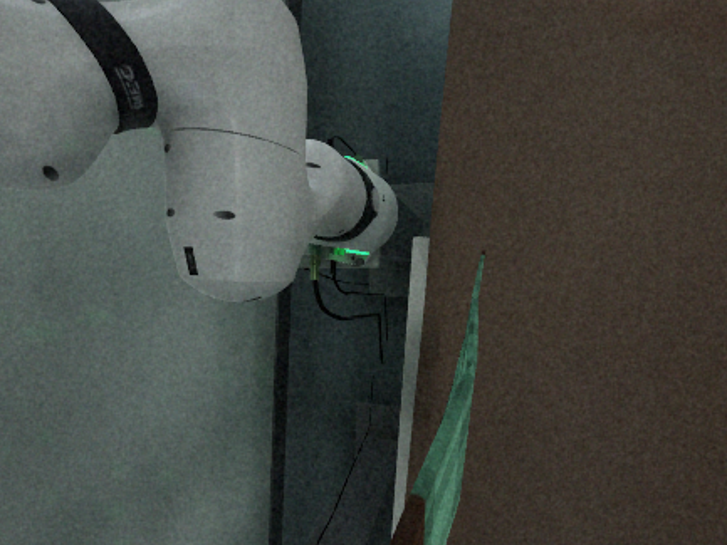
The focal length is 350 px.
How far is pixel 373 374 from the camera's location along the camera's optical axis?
4.302ft

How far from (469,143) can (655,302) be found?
32.7 centimetres

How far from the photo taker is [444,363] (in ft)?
1.63

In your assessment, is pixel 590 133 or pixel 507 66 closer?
pixel 590 133

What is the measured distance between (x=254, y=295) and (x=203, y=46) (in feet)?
0.57

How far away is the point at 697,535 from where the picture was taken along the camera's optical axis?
384 millimetres

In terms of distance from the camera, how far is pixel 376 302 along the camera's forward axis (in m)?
1.31

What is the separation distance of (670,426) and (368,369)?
1011mm

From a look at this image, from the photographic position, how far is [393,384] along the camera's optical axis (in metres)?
1.29

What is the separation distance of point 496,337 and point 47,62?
0.48 meters

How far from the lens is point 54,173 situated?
246 mm

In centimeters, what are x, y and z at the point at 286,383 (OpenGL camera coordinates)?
(-29.4, -46.2, -141.1)

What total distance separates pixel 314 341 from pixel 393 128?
0.84m

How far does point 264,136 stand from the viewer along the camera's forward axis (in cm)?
28.4

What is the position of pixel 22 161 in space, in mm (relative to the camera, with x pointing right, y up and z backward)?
(-188, 59, -230)

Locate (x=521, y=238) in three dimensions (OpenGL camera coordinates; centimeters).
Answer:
(22.3, 4.3, -46.4)

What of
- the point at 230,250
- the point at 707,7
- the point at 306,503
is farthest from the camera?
the point at 306,503

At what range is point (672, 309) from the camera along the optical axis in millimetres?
403

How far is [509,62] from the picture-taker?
47.3 centimetres

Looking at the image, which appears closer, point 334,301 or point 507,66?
point 507,66

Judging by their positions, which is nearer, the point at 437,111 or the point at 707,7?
the point at 707,7

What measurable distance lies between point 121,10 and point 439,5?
4.258 ft

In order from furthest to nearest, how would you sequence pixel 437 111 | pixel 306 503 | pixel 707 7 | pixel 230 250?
pixel 306 503 > pixel 437 111 > pixel 707 7 > pixel 230 250
